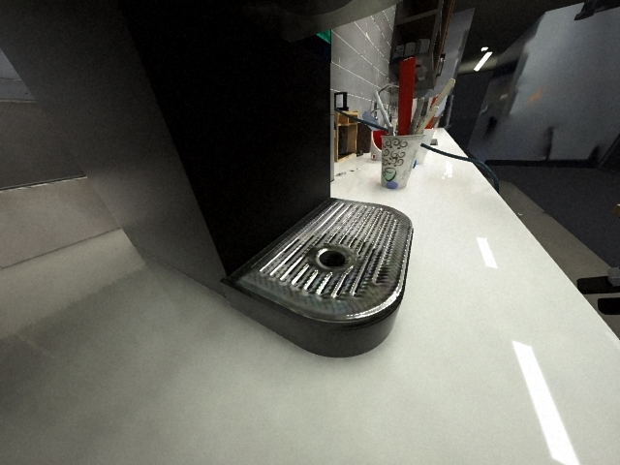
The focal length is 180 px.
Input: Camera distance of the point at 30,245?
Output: 259 millimetres
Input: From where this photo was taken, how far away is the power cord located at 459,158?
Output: 454 millimetres
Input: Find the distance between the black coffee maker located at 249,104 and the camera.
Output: 130 millimetres
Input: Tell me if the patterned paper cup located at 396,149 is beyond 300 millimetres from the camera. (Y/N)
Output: Y
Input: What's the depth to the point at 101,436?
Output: 100 millimetres
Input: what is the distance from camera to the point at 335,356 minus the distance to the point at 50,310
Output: -54 millimetres
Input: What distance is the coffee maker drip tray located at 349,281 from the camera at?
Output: 134 millimetres
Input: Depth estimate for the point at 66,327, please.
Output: 161 millimetres
